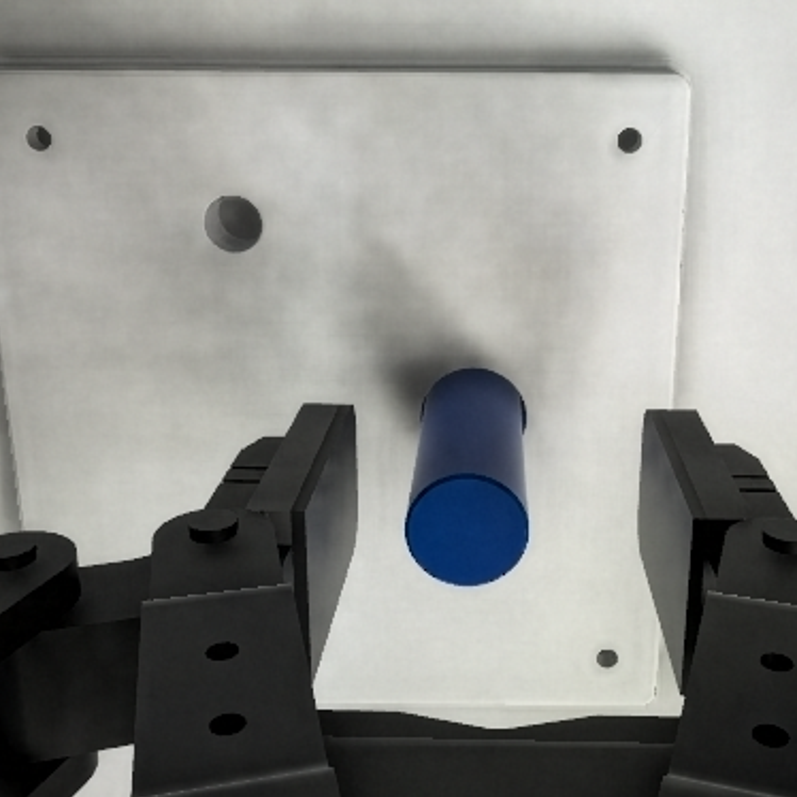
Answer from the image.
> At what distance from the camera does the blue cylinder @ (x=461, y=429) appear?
15.5 centimeters.
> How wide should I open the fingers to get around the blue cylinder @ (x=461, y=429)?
1.5 centimeters.
